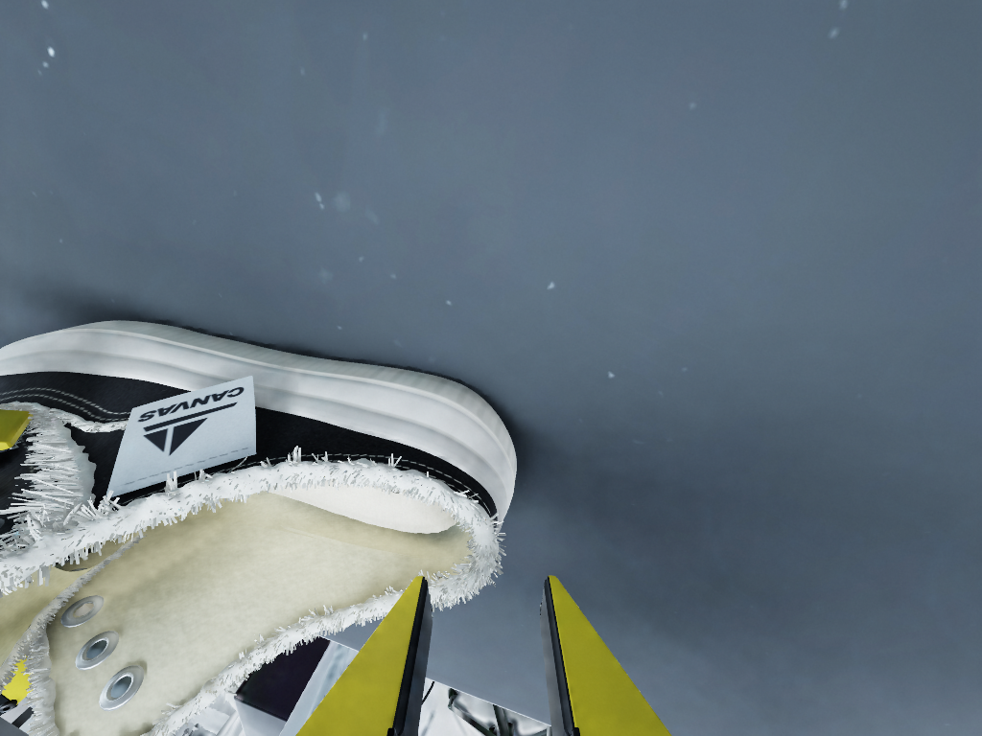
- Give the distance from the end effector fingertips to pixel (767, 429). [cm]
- 10.8 cm
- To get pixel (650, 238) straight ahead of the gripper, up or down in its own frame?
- up
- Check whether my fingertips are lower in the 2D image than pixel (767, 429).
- yes
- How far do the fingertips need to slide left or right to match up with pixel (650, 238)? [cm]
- right 4.9 cm
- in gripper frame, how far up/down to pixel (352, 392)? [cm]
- up 3.9 cm
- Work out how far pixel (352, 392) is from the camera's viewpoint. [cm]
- 12.3 cm
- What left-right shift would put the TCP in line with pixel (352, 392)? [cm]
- left 4.8 cm
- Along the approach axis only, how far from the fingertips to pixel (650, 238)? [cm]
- 4.7 cm
